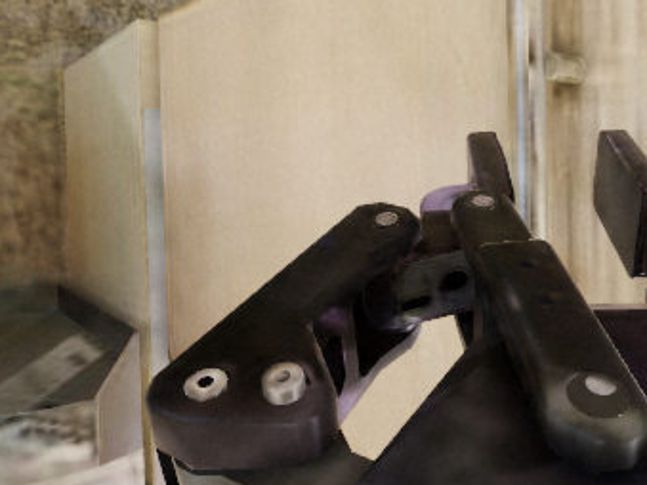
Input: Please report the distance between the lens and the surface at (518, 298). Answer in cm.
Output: Around 8.9 cm
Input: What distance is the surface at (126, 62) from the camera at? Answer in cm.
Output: Around 54.3 cm
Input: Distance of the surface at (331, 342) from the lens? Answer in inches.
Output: Around 4.3 in
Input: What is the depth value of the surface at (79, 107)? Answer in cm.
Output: Around 69.5 cm
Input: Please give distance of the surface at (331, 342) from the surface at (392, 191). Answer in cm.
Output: Around 19.4 cm
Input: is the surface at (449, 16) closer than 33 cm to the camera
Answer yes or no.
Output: Yes
